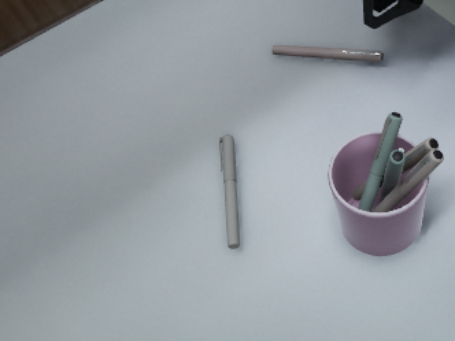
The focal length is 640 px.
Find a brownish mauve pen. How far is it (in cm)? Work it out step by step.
Pixel: (302, 52)
Endpoints: (271, 49), (331, 53)
Span in pixels = sqrt((331 - 271)^2 + (53 - 49)^2) = 60 px
True span: about 7.7 cm
Distance from the camera = focal length * true span / span in pixels = 640 * 7.7 / 60 = 82.1 cm
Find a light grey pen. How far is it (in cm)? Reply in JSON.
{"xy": [232, 226], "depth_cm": 65.5}
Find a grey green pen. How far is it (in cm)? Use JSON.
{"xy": [369, 192], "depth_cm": 61.3}
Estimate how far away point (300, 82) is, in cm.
77.3
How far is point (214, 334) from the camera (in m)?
0.605
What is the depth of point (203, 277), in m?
0.640
